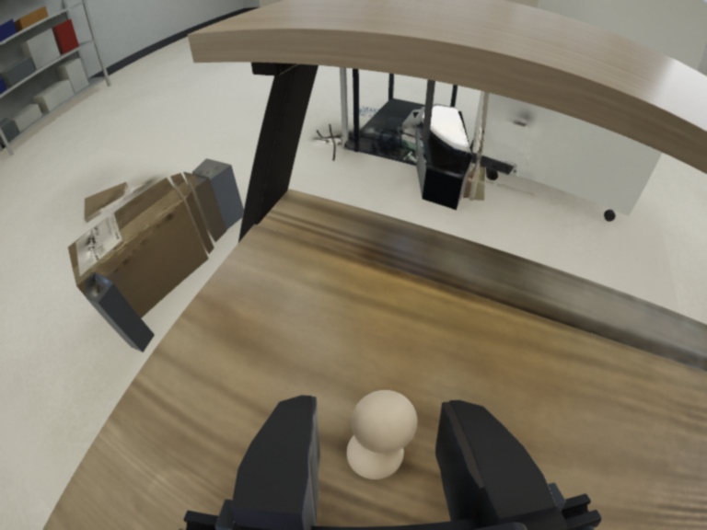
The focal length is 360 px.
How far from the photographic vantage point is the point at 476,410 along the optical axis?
9.6cm

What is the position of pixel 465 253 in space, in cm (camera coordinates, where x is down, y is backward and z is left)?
(-0.7, -22.2, -7.1)

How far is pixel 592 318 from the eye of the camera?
0.610 feet

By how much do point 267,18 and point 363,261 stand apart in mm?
142

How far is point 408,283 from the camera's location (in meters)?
0.20

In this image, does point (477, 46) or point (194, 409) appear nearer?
point (477, 46)

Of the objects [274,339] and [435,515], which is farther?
[274,339]

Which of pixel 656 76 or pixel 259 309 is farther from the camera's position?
pixel 259 309

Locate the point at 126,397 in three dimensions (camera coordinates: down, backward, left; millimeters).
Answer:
(70, -156, 119)

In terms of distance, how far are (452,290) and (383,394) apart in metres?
0.11

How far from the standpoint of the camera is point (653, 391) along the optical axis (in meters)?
0.15

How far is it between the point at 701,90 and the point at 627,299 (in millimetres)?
141

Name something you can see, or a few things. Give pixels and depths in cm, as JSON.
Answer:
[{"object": "wooden pawn", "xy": [383, 452], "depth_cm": 9.6}]

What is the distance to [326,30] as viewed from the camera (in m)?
0.11

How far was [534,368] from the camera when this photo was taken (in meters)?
0.17

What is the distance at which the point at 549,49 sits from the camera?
10.6cm

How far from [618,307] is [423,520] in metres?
0.17

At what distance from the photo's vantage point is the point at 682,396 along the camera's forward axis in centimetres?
14.2
